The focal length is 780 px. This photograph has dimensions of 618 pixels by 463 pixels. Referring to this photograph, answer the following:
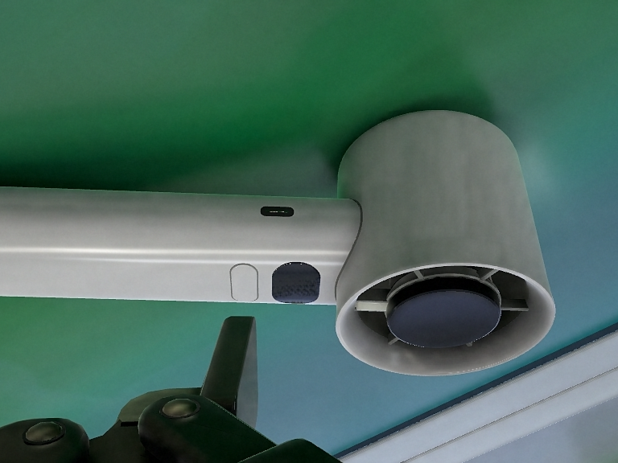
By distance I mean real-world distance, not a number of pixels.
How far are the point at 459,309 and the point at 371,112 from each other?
0.200 feet

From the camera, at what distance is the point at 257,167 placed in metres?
0.231

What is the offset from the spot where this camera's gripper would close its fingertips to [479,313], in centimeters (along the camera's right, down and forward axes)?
(1.2, -0.1, 3.2)

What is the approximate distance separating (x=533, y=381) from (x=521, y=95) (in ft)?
0.626

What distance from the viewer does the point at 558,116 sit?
0.774 ft

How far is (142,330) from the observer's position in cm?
29.0

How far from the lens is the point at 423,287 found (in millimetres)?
197

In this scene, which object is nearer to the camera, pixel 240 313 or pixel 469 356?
pixel 469 356

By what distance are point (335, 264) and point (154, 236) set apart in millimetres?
47

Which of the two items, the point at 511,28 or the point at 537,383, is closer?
the point at 511,28

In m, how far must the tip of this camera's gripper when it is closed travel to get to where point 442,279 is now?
0.027

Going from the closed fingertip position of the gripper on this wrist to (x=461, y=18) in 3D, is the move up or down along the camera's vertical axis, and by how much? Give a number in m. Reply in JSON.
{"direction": "up", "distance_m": 0.077}

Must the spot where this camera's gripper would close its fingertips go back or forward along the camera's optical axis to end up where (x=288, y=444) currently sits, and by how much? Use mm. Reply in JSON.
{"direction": "back", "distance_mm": 74}

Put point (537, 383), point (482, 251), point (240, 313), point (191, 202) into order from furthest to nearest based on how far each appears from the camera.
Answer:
1. point (537, 383)
2. point (240, 313)
3. point (191, 202)
4. point (482, 251)

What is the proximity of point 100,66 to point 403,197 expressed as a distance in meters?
0.082

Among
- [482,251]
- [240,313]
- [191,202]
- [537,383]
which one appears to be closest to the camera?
[482,251]

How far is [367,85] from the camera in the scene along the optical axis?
0.213 meters

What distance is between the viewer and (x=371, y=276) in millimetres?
191

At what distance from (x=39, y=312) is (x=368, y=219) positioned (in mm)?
130

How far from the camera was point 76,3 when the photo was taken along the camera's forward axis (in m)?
0.180

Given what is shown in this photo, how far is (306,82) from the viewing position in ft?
0.682

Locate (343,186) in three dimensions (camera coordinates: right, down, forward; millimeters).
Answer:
(10, -13, 223)

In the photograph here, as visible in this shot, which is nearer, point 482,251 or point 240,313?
point 482,251

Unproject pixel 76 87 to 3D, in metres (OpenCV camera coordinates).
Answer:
(-0.058, -0.036, 0.198)

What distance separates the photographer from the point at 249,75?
0.203 meters

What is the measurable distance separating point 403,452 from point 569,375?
9.9 cm

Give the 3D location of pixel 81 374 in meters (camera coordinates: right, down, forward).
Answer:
(-0.088, 0.055, 0.308)
